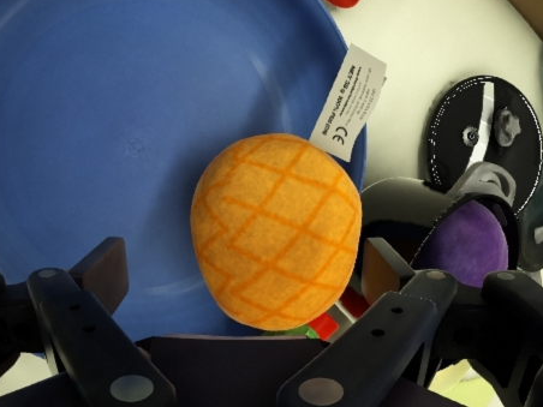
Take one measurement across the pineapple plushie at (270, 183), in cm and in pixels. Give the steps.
Actual span ≈ 7.2 cm
Edge pixels: (204, 172), (360, 198)
Span in the image = √((360 - 204)² + (198 - 172)²) = 158 px
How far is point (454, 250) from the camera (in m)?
0.176
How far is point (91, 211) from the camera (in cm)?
20.0
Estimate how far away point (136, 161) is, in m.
0.206
